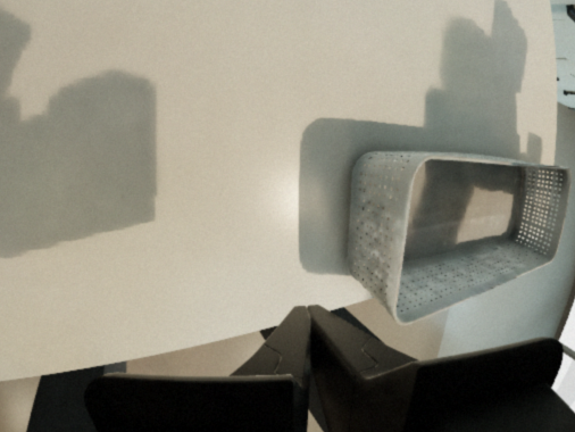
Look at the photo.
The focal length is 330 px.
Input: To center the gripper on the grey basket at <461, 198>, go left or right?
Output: right
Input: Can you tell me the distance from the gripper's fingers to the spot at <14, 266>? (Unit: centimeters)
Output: 16.0
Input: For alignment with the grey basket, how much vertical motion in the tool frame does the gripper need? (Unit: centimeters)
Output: 2.6 up
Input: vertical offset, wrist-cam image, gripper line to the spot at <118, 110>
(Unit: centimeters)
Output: 8.1 up
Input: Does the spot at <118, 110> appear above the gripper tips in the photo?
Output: Yes
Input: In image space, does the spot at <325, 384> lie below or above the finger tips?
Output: Below
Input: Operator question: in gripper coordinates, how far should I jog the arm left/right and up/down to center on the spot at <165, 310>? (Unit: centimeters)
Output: 7.6 left, 3.3 down
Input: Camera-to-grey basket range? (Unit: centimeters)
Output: 24.5
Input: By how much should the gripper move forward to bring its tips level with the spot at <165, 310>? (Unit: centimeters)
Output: 6.9
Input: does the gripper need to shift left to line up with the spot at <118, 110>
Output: Yes
